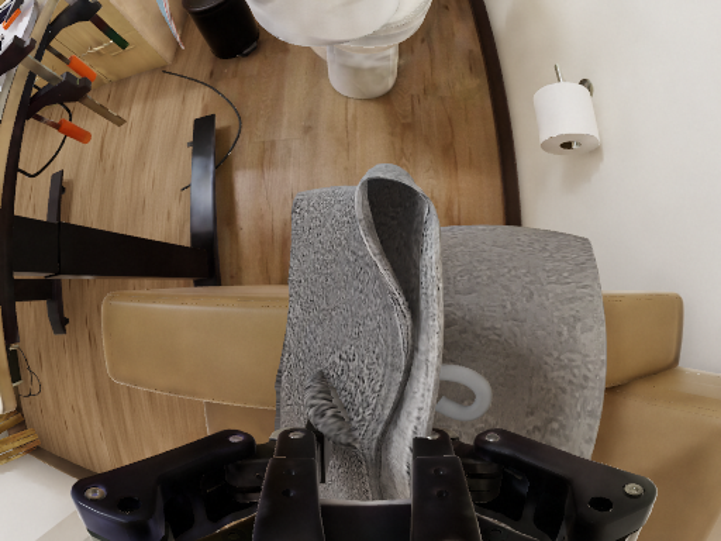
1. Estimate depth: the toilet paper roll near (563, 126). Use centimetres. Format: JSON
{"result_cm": 45.8}
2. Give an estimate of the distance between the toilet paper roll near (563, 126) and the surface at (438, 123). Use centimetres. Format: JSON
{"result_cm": 58.4}
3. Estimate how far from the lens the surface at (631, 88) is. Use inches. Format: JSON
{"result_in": 14.4}
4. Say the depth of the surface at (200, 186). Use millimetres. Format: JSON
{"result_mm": 908}
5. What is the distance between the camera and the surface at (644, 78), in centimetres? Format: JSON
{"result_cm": 32.9}
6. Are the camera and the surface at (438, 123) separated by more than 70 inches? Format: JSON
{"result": false}
